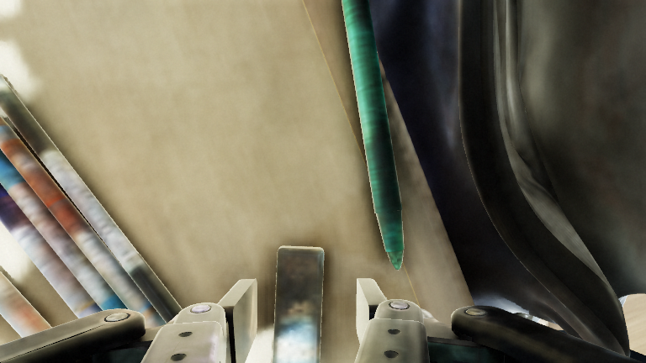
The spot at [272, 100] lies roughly 86 millimeters from the fingertips.
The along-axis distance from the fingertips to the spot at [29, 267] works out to 12 millimeters.
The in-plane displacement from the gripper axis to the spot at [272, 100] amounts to 16 millimeters left and 84 millimeters up.
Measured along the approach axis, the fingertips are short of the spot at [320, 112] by 12 millimeters.
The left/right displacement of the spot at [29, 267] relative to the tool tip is 120 millimeters left.
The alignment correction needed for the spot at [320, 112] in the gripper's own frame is 5 millimeters right and 78 millimeters up.
